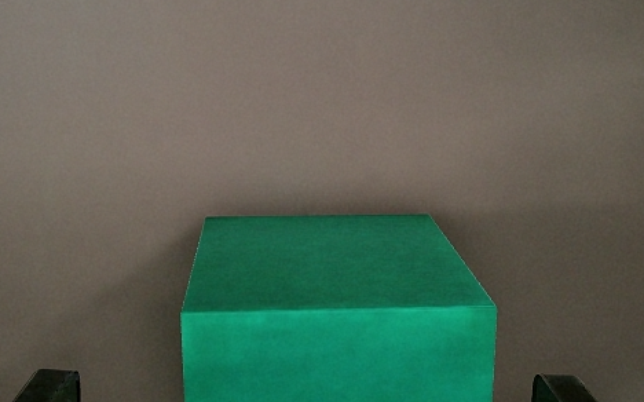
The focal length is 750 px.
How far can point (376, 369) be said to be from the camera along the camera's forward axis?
11.7 cm

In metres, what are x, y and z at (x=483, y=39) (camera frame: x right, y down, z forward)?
(0.033, -0.033, 0.155)

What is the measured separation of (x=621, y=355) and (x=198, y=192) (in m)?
0.103

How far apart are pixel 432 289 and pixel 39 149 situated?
87 mm

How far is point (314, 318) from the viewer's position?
11.4 cm

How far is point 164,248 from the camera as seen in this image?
162 millimetres

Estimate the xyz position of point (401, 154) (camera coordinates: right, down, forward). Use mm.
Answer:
(17, -10, 160)

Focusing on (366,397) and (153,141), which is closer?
(366,397)

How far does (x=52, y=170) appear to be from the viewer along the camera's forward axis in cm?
15.6

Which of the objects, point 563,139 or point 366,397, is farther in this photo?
point 563,139

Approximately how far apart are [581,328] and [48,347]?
12.0 centimetres

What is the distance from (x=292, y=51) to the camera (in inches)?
6.03

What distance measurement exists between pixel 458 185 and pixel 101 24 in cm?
8.2

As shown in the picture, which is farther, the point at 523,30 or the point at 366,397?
the point at 523,30

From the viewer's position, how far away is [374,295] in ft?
0.391

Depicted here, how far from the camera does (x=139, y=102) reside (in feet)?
0.504

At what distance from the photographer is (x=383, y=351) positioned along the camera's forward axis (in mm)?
116

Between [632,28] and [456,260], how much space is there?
65mm

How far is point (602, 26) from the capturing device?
156mm

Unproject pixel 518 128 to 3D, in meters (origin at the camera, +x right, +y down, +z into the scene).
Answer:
(0.041, -0.015, 0.161)

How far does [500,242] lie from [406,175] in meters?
0.026
